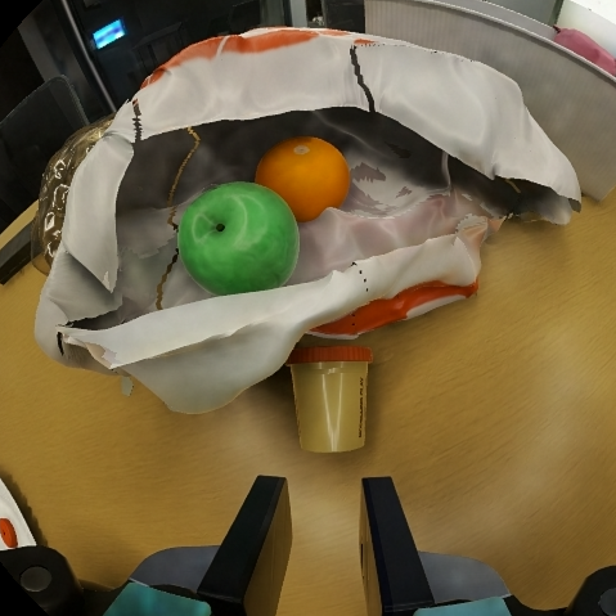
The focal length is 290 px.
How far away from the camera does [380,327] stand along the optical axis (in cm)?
19.6

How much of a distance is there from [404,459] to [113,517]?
0.765ft

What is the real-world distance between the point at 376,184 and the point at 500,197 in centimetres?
12.0

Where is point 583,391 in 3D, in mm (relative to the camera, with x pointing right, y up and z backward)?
(218, -70, -154)

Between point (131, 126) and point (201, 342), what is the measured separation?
136 mm

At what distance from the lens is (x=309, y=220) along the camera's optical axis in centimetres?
21.8

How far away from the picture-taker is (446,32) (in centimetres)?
18.4

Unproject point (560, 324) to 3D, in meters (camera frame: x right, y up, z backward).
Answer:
(0.208, -0.015, -0.179)

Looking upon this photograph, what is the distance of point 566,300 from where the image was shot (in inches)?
7.31

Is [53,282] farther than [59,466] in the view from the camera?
No

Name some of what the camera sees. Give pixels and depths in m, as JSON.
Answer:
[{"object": "green apple", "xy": [262, 246], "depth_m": 0.155}, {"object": "black rectangular block", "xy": [21, 250], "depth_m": 0.267}, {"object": "yellow container", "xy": [333, 430], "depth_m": 0.140}]

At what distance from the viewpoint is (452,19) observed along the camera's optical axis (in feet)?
0.547

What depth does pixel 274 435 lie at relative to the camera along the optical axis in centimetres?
17.8

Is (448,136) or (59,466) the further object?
(59,466)

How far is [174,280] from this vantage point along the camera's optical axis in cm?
18.3

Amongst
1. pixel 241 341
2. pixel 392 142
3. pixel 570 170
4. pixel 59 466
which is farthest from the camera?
pixel 392 142

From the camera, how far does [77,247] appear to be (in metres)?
0.125

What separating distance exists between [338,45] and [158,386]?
0.805 feet
